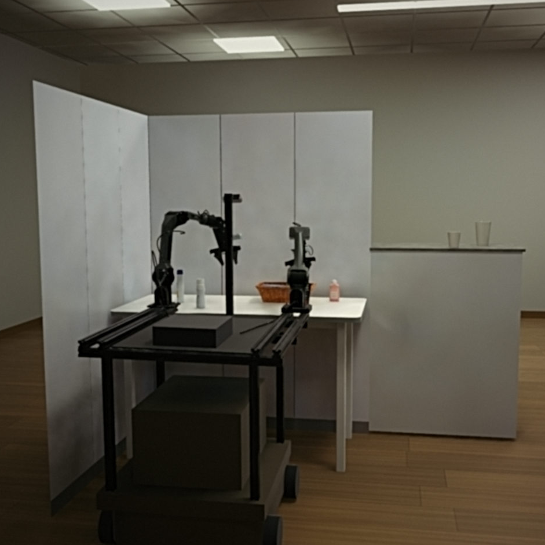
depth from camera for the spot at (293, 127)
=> About 12.1 ft from the camera.
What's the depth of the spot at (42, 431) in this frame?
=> The depth is 12.8 ft.
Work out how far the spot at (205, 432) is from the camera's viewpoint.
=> 8.2 ft, roughly.
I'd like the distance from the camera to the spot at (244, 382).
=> It's roughly 9.5 ft from the lens.
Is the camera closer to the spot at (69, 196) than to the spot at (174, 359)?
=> no
